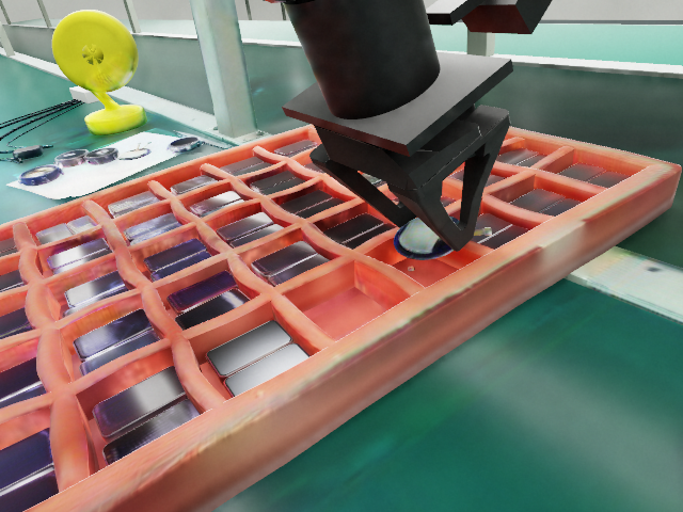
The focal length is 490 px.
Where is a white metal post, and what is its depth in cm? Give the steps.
Position in the image: (225, 68)
Endpoints: (204, 71), (245, 61)
Size in pixels = √((245 - 204)² + (71 - 61)²) = 42 px
Physical size ≈ 5.8 cm
Distance = focal length · physical size / size in pixels = 490 · 5.8 / 42 = 67.7 cm
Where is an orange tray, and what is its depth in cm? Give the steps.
Position in the image: (353, 317)
Endpoints: (44, 388), (679, 176)
Size in pixels = √((679 - 44)² + (388 - 176)²) = 669 px
Physical size ≈ 41.7 cm
Distance = focal length · physical size / size in pixels = 490 · 41.7 / 669 = 30.5 cm
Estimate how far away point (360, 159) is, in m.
0.240
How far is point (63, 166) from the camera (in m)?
0.650
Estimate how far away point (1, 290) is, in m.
0.348
